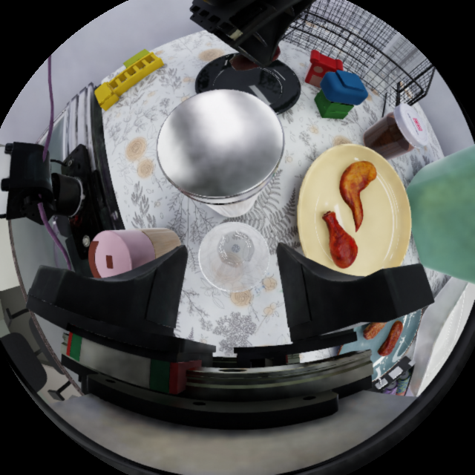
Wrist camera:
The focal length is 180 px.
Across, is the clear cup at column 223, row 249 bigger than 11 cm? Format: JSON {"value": false}
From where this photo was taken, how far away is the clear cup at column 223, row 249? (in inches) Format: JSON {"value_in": 8.3}
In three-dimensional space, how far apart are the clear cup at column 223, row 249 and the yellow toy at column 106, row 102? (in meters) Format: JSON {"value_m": 0.328}
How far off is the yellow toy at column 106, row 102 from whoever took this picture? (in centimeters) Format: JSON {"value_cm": 19.0}
